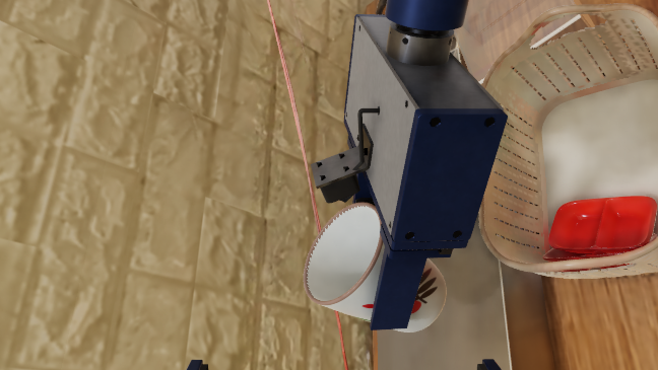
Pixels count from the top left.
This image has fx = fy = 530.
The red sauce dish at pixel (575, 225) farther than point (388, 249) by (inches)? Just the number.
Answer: 8.5
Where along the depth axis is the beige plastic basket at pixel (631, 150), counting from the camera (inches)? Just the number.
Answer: 20.3
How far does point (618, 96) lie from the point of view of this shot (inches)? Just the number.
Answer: 21.3
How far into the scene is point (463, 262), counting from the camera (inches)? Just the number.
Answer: 19.8
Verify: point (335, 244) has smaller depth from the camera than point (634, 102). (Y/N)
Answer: Y.
